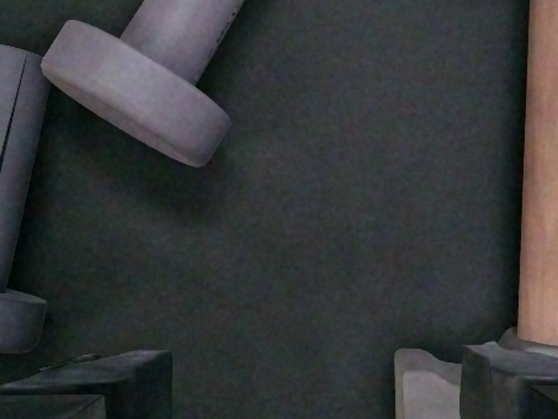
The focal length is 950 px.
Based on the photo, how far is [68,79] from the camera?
6.27 inches

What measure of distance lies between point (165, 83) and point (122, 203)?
1.73 inches

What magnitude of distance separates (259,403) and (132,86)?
0.077 metres

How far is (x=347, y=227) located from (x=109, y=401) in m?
0.099

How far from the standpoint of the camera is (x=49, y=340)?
0.199 m

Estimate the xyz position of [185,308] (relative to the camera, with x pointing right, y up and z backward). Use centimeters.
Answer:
(-1.9, -2.1, -19.7)

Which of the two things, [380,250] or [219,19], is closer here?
[219,19]

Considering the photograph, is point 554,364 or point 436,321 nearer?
point 554,364

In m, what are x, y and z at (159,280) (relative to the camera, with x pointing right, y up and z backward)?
(-0.025, -0.015, -0.196)

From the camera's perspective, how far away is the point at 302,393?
19.8cm

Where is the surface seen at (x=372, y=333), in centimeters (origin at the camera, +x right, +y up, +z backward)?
(1.9, -2.6, -19.6)

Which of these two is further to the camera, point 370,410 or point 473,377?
point 370,410

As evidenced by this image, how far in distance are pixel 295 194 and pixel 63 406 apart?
0.341 ft

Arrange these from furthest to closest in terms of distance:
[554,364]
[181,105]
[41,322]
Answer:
[41,322]
[181,105]
[554,364]

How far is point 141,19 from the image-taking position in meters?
0.169

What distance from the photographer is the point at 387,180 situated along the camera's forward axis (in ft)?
0.629

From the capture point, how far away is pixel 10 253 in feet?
0.592

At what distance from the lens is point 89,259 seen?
196 mm

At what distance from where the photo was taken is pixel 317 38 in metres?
0.189

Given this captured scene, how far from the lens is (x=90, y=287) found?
0.197 m

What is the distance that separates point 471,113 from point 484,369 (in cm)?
8.7

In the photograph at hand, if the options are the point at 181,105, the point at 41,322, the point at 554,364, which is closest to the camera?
the point at 554,364
